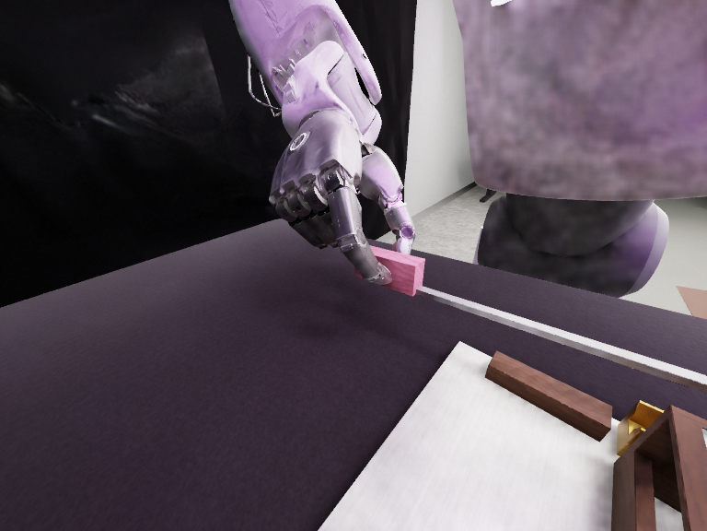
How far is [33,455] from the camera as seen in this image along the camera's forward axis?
0.163 metres

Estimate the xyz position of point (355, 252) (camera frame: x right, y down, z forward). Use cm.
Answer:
(0.2, -0.9, 16.3)

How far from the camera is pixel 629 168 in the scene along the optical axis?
0.226 m

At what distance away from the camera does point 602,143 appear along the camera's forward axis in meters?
0.222

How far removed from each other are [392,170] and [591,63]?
0.181 meters

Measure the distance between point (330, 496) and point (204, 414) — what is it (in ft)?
0.371

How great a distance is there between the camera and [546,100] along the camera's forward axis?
0.226m

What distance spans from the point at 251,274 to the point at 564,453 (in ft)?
1.252

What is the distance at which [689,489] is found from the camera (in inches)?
3.25

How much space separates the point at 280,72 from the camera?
241 millimetres

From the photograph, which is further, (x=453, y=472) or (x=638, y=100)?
(x=638, y=100)

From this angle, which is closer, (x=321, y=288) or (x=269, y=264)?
(x=321, y=288)

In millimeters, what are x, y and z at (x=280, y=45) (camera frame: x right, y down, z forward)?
(-77, -232, 248)

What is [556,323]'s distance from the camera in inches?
9.39

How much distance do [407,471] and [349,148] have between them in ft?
0.707

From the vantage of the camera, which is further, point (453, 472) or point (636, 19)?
point (636, 19)

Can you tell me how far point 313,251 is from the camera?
43.3 centimetres
